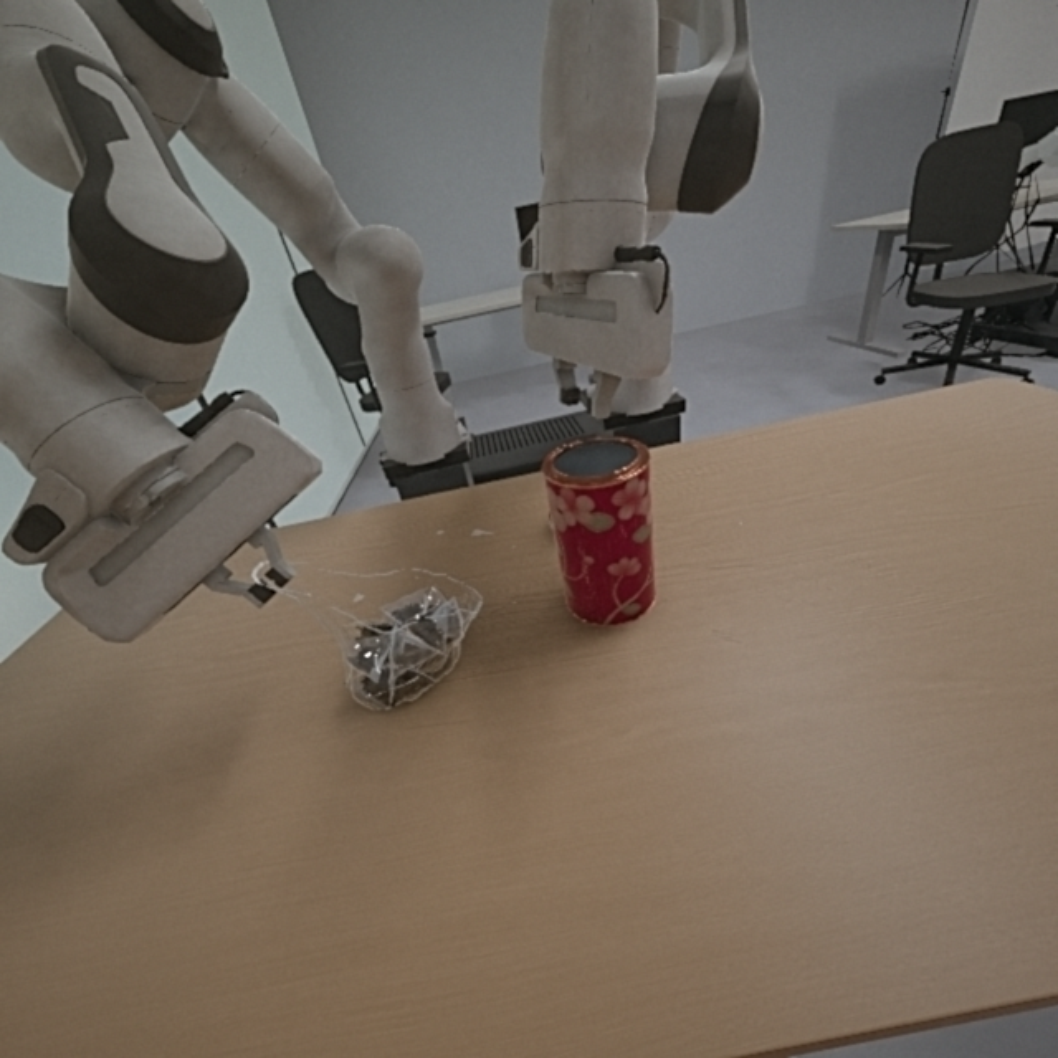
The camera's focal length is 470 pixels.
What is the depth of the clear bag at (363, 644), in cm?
43.7
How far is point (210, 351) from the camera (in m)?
0.374
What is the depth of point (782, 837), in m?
0.309
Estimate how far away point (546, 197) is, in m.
0.365
